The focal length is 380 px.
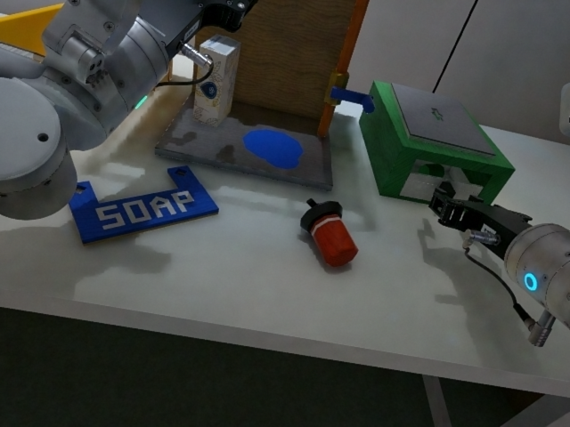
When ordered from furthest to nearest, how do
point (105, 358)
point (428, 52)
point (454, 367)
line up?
point (105, 358) → point (428, 52) → point (454, 367)

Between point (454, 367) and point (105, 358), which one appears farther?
point (105, 358)

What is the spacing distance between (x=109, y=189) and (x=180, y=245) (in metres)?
0.106

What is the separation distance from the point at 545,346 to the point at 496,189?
20.0 centimetres

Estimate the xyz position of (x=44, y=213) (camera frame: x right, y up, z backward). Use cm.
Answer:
(-15.9, 0.0, -25.0)

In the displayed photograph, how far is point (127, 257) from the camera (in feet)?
1.078

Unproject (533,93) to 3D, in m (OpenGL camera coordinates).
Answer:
(0.484, 0.233, -0.736)

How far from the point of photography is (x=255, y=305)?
31.9cm

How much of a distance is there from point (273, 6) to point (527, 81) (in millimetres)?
526

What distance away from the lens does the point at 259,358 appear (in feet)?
3.549

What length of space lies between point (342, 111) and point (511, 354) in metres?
0.467

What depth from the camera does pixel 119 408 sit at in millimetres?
908

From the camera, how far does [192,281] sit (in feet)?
1.062

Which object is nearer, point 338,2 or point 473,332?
point 473,332

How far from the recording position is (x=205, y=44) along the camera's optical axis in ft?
1.496

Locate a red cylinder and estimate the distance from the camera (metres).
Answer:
[337,239], 0.355 metres

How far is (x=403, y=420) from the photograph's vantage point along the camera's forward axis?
1.034 meters

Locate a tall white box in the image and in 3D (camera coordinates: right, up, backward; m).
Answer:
(208,108), at (-0.100, 0.137, -0.495)

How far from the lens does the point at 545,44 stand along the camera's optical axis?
68.0cm

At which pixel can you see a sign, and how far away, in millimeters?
[153, 206], 371 millimeters

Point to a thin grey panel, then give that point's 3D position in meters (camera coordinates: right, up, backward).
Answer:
(425, 126), at (0.179, 0.111, -0.483)
